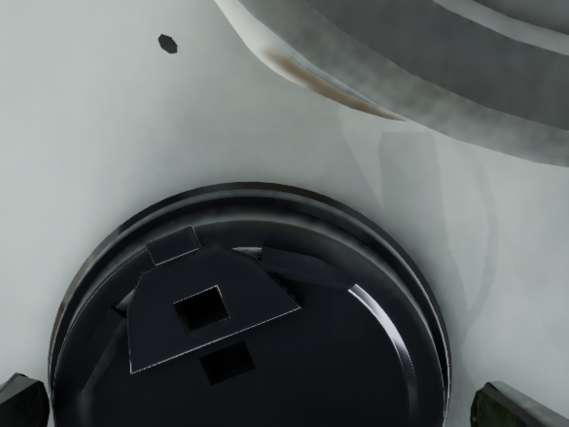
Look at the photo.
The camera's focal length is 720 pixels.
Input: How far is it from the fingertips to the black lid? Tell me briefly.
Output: 0.008 meters away.
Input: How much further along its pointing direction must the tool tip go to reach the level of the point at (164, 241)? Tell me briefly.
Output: Approx. 0.017 meters.
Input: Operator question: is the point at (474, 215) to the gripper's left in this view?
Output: no
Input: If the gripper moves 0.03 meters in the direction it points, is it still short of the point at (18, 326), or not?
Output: no
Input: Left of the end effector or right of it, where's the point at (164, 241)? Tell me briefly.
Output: Left!
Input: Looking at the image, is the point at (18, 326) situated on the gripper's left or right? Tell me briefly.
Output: It's left for the point at (18, 326).
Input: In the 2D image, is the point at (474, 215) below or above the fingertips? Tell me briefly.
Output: In the 2D image, the point at (474, 215) is above the fingertips.
